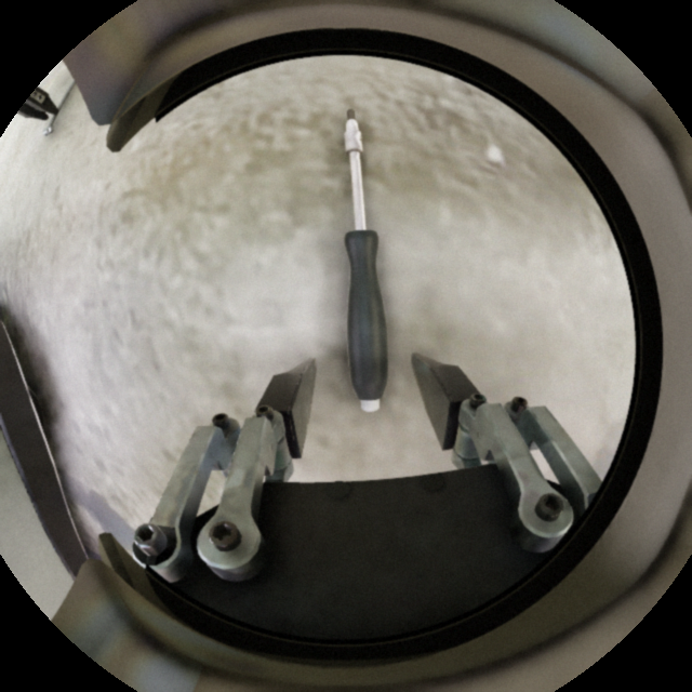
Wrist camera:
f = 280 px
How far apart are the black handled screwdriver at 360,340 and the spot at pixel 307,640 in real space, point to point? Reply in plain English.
13.0 cm or so.
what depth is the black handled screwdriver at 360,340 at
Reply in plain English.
13.7 cm or so.
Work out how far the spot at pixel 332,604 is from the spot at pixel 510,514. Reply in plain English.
That's roughly 3.5 cm.
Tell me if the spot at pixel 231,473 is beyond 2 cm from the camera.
yes
